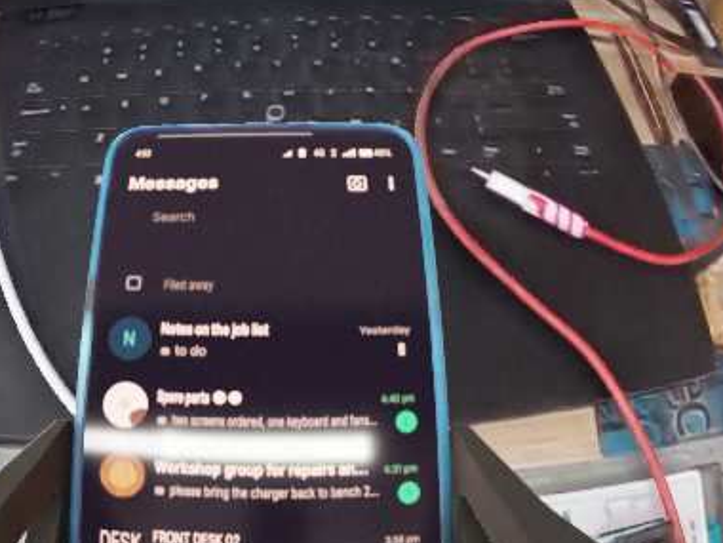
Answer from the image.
Could you estimate how far the black smartphone near <284, 317> is from the camera?
(1) 12cm
(2) 20cm
(3) 32cm
1
Could you estimate how far the spot at pixel <99, 442> is from the camera?
(1) 22cm
(2) 11cm
2
Could you estimate how far the spot at pixel <295, 431> is from the camera?
(1) 6cm
(2) 12cm
2
Could you estimate how far the spot at pixel <661, 202> is from the camera?
(1) 12cm
(2) 25cm
2
Could you estimate how far the spot at pixel <619, 168> is from the camera?
(1) 68cm
(2) 42cm
(3) 26cm
3
